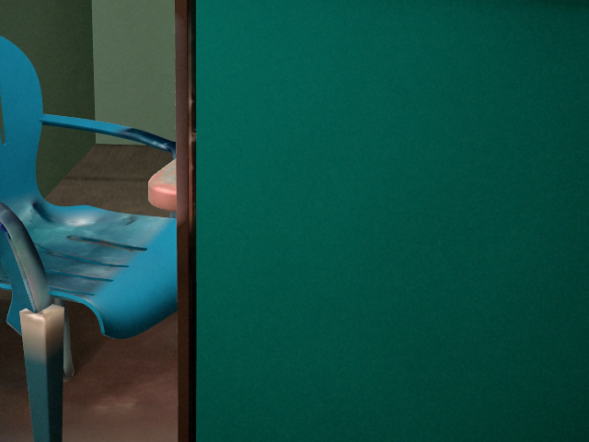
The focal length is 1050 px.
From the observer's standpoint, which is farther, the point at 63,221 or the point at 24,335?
the point at 63,221

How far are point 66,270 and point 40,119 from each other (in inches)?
14.17

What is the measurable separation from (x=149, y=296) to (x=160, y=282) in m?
0.06

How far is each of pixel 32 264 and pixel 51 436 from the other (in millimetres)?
298

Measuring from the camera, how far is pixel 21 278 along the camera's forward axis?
1.70 m

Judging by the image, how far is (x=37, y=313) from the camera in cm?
172.2

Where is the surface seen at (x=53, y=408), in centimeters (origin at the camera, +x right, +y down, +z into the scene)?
(-40.5, 31.5, 176.6)

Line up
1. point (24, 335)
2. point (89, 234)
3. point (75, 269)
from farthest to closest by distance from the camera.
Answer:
point (89, 234) → point (75, 269) → point (24, 335)

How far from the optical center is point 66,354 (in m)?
2.31

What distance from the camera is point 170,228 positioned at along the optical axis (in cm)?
208.5

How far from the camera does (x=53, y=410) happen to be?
5.797 ft

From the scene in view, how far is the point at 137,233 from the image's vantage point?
210.3cm

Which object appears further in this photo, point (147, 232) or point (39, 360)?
point (147, 232)

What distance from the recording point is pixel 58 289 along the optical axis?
1.87m

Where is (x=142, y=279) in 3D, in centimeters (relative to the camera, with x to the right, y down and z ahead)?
(-27.7, 10.6, 191.2)

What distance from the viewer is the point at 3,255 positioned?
1.71 meters

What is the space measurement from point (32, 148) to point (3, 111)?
9.9cm
